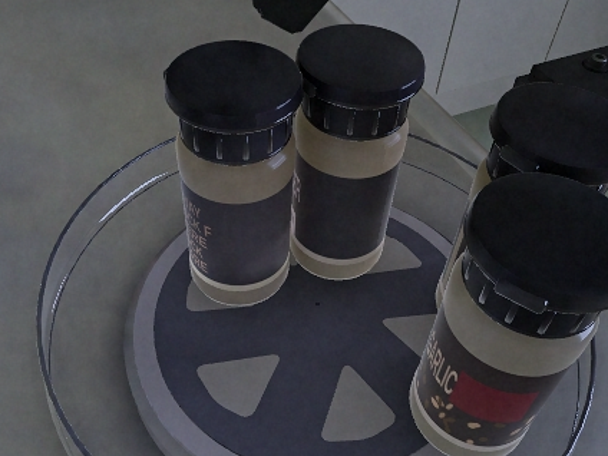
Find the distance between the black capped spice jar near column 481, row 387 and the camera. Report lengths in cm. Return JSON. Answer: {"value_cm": 17.7}
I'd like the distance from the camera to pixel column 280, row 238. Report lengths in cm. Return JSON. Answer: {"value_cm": 23.0}
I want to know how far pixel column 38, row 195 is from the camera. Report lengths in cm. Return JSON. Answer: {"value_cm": 31.0}
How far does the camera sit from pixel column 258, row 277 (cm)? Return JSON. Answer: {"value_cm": 23.7}
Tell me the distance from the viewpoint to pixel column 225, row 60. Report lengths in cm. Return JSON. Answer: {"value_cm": 19.7}
